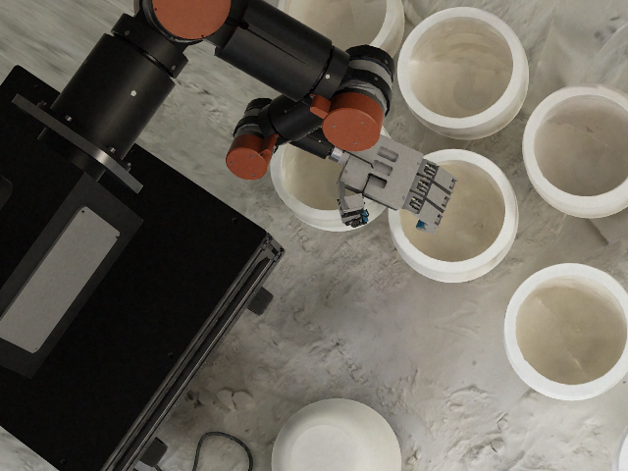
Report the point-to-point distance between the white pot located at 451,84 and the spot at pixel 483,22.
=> ~0.17 meters
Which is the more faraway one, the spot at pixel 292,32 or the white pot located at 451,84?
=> the white pot located at 451,84
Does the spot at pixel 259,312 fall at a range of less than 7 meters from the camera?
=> yes
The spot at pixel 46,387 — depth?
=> ~2.84 meters
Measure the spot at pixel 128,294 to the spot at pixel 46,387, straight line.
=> ~0.20 meters
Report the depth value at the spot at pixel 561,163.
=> ~3.10 meters
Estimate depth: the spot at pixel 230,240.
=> ~2.84 meters
